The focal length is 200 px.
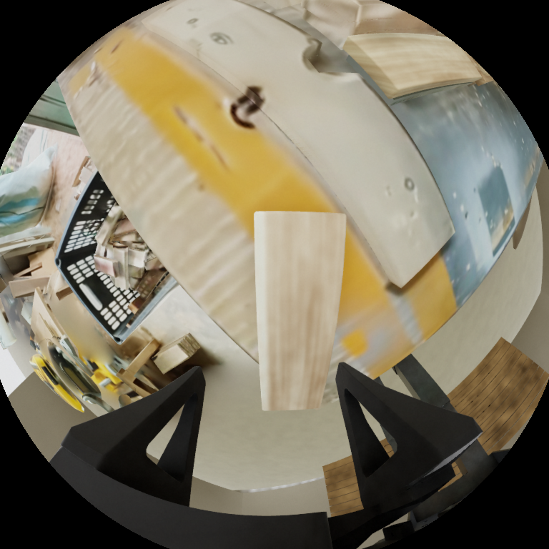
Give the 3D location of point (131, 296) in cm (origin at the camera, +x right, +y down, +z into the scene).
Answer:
(-49.9, 7.6, 58.4)

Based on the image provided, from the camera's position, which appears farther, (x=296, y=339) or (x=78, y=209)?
(x=78, y=209)

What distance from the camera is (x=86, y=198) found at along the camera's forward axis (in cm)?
32.8

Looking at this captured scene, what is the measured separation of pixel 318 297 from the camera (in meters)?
0.110

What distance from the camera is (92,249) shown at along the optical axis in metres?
0.512

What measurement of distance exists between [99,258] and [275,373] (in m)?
0.659

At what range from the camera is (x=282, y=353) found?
0.395 ft

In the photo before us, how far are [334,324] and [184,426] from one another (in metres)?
0.100

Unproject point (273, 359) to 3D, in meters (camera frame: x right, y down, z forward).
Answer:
(-0.001, 0.055, 0.122)

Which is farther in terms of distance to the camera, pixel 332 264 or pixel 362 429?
pixel 332 264

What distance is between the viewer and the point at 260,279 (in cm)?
10.6

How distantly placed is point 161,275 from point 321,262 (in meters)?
0.618

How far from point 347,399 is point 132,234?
66.4 cm

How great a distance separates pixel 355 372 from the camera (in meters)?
0.080

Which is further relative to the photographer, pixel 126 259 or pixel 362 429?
pixel 126 259

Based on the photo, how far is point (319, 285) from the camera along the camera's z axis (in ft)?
0.354

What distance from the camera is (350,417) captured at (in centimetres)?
7.5

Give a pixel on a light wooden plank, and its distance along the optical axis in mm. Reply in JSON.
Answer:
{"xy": [304, 264], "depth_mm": 104}
